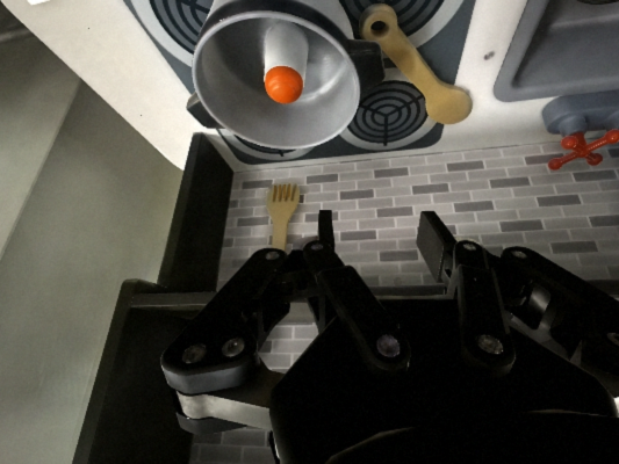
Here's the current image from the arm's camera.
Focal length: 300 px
In this photo, does the wooden spoon near column 455, row 107 lie less than 40 cm from the point the shot was taken from? True or false? true
In this photo, does the red cross tap handle near column 574, row 142 lie less than 40 cm from the point the shot was taken from? True or false? true
In this photo, does the wooden utensil near column 278, row 204 lie less than 70 cm from the point the shot was taken from? True or false? true
In this photo, does the spot at column 519, row 367 lie less than 3 cm from the point the shot was taken from? True or false? false
In this photo, does the spot at column 343, row 303 lie less than 20 cm from the point the shot was taken from? True or false? true
In this photo, does the spot at column 271, row 135 lie less than 40 cm from the point the shot was taken from? True or false? true
Measure the wooden spoon near column 455, row 107 to the wooden utensil near column 278, row 204, straight line. Use cm. Reply in plain English. About 22.9 cm, straight-line.
